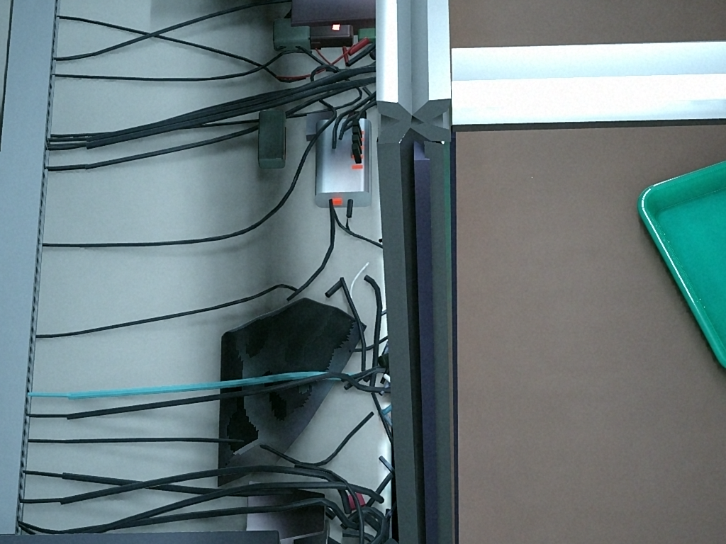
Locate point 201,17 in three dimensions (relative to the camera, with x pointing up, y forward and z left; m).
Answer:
(0.296, 2.804, 0.187)

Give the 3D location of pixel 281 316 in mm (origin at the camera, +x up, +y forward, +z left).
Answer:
(-47, 2559, 87)

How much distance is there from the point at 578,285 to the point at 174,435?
460 millimetres

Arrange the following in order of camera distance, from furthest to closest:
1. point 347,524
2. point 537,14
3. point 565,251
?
point 537,14 → point 565,251 → point 347,524

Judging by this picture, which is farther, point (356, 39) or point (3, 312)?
point (356, 39)

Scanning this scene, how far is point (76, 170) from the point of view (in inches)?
106.71

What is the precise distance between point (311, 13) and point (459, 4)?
172mm

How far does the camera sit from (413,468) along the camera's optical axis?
1612mm

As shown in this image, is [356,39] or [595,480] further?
[356,39]

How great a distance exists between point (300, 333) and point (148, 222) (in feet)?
0.79

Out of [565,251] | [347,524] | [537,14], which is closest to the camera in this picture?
[347,524]

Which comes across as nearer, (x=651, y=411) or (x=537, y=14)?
(x=651, y=411)

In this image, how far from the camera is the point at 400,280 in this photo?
1417 mm

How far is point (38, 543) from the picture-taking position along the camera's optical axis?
237.6cm

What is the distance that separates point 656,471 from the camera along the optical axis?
245.5 centimetres

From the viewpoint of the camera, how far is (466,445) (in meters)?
2.48

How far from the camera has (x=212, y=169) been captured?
8.867ft

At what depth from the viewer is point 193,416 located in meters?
2.53

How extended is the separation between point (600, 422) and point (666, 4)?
1.845 ft

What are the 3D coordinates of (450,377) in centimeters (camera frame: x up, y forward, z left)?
(-6.7, 151.6, -5.5)

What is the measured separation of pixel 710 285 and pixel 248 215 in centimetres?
51.1

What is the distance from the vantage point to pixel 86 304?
2.61 meters

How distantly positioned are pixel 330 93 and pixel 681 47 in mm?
1478
